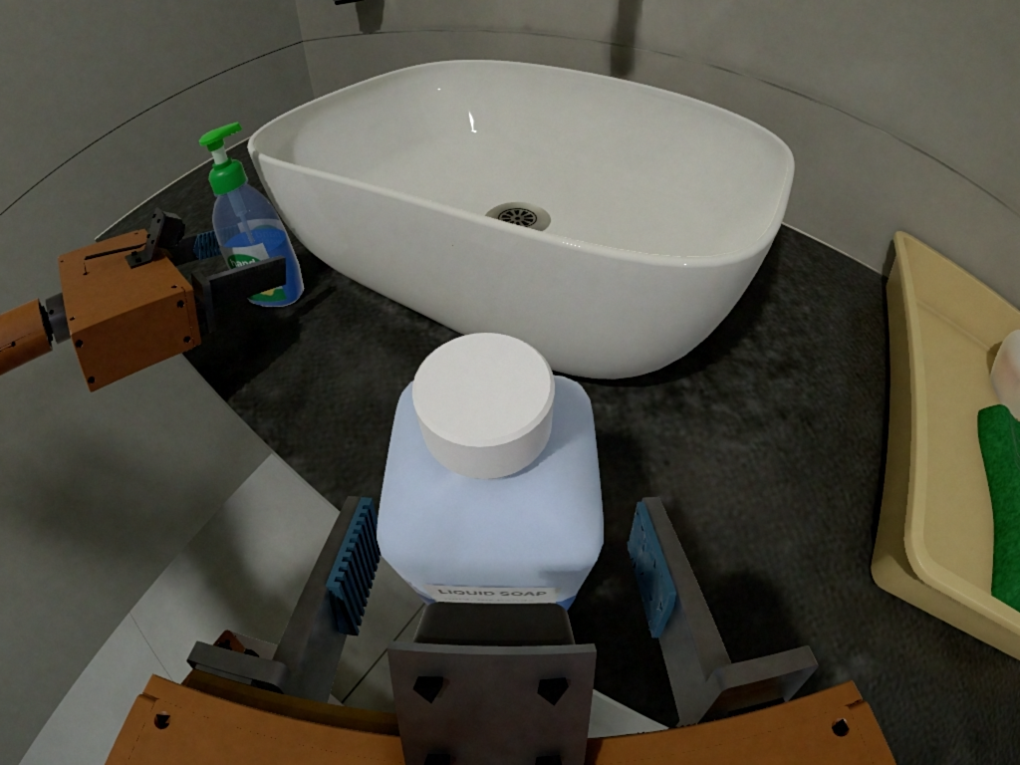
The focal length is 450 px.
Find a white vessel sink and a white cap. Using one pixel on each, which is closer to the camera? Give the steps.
White vessel sink: pixel (489, 222), depth ≈ 20.4 cm
White cap: pixel (484, 408), depth ≈ 9.9 cm
Depths: 9.9 < 20.4
Answer: white cap
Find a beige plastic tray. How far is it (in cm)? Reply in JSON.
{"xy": [951, 526], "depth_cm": 21.7}
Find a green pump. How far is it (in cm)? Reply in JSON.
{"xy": [228, 174], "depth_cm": 26.7}
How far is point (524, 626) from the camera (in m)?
0.060
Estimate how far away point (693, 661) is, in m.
0.090
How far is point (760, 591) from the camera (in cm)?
21.5
